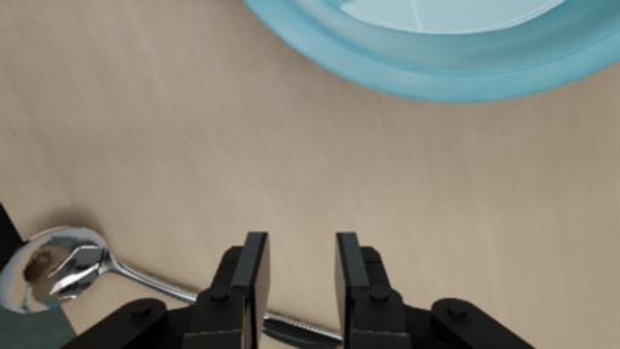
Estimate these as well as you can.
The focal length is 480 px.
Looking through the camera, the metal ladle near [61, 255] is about 36 cm away.
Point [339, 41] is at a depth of 21 cm.
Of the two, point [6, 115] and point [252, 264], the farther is point [6, 115].
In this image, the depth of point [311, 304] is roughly 38 cm.
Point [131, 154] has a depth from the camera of 34 cm.
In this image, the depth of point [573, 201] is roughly 34 cm.
